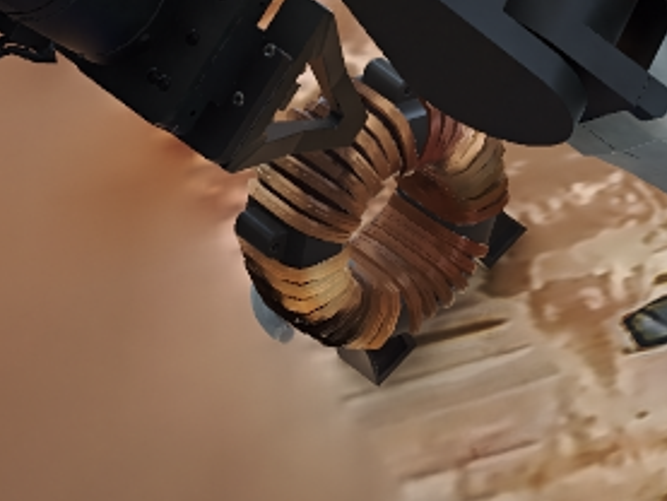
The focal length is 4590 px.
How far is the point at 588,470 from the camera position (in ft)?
5.739

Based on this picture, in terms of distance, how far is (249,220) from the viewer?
1740 millimetres

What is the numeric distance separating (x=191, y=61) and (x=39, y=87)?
14.27 inches

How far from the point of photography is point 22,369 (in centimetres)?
188.7

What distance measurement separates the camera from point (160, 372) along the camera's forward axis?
6.096 ft

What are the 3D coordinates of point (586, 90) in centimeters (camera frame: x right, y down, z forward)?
(7.7, -4.9, 140.5)

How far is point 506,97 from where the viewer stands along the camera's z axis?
1406 millimetres

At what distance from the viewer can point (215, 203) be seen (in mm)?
1895

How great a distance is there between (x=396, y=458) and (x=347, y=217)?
0.361 feet

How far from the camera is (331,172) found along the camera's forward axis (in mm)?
1727

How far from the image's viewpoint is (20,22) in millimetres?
1606

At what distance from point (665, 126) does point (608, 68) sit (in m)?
0.030

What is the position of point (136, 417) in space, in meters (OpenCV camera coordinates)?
(-0.079, 0.067, 1.850)

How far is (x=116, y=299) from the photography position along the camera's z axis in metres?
1.888

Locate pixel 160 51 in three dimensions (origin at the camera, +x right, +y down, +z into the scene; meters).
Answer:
(-0.061, -0.070, 1.624)

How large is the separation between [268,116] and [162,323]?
0.260m
